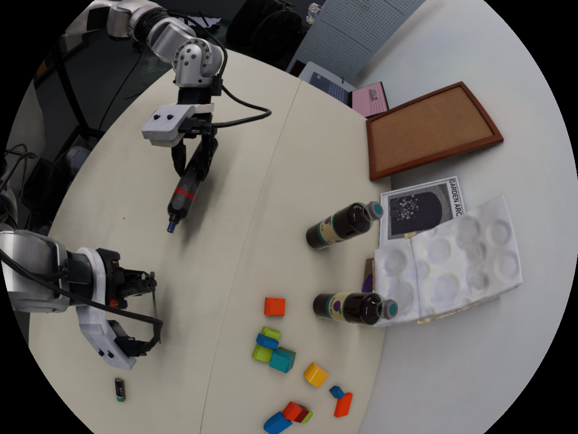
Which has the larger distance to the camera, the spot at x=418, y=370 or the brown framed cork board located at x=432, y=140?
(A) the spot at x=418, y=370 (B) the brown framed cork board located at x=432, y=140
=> B
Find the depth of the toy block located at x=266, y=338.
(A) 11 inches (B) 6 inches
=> A
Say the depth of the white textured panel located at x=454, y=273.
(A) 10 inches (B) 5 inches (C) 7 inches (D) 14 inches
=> A
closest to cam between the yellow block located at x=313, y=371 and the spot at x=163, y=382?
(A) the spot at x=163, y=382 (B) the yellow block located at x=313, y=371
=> A
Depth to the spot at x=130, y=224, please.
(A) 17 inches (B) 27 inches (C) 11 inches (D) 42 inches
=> C
